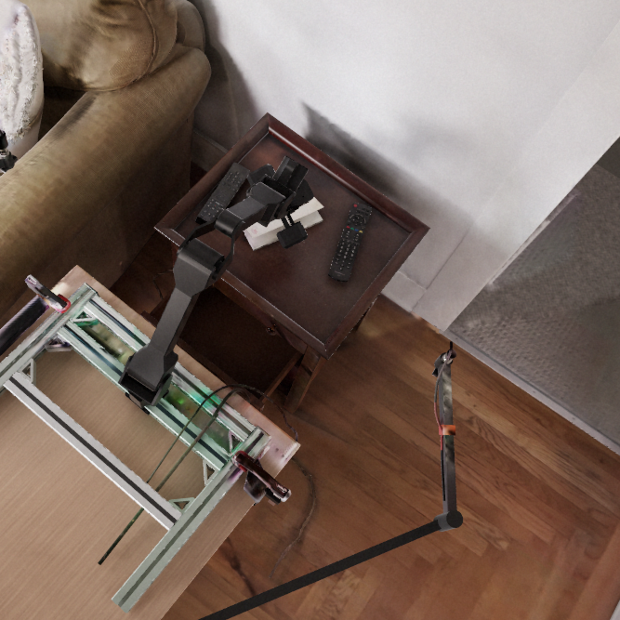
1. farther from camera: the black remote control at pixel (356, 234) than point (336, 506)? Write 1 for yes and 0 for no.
0
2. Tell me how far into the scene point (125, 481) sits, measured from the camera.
1.41 m
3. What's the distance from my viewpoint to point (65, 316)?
1.52 m
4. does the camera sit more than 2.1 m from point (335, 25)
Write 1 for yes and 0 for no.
0
